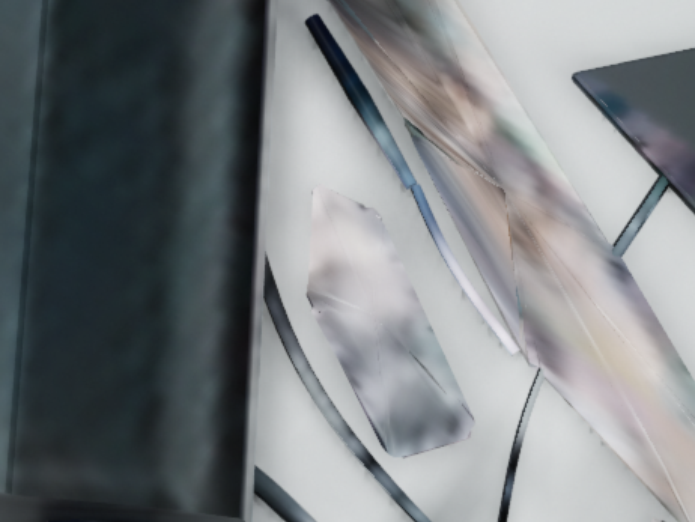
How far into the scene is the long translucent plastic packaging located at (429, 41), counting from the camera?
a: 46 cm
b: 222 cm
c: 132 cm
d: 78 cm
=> d
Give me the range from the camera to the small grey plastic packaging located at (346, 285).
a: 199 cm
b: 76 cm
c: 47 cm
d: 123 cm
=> b
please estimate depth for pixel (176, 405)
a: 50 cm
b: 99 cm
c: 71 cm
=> c
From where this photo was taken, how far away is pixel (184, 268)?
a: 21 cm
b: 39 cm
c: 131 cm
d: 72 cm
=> d
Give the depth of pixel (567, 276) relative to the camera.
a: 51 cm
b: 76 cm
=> b
